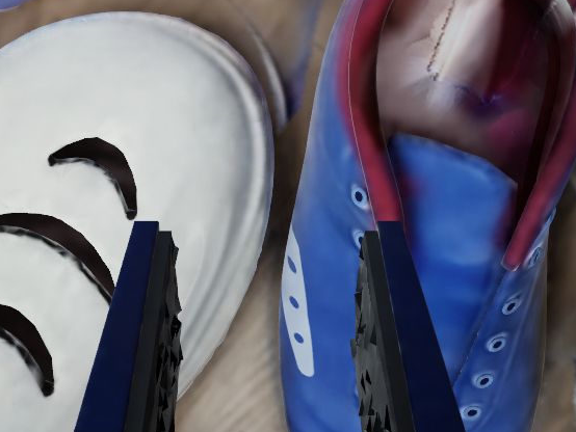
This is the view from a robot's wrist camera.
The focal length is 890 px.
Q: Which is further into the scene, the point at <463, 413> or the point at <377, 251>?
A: point at <463, 413>
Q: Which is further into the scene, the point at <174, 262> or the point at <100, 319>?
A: point at <100, 319>
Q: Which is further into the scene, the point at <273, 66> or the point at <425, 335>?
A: point at <273, 66>
